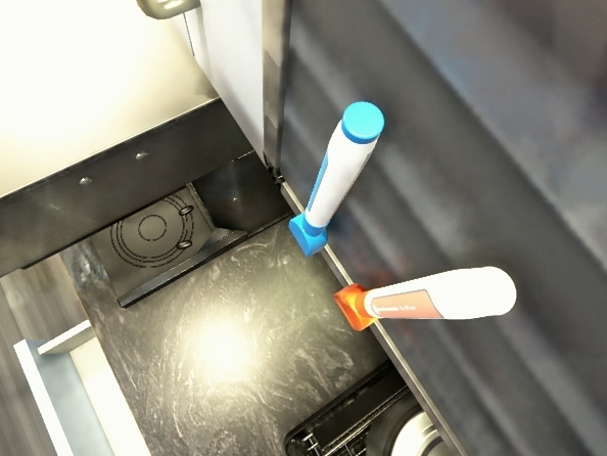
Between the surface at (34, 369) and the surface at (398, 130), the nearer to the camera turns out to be the surface at (398, 130).
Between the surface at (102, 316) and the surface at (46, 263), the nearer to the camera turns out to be the surface at (102, 316).
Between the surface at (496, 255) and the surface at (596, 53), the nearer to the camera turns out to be the surface at (596, 53).
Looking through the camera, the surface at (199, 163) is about 351 millimetres away.
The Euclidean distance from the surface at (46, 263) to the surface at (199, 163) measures 1458 millimetres.
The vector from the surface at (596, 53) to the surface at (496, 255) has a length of 44 millimetres.
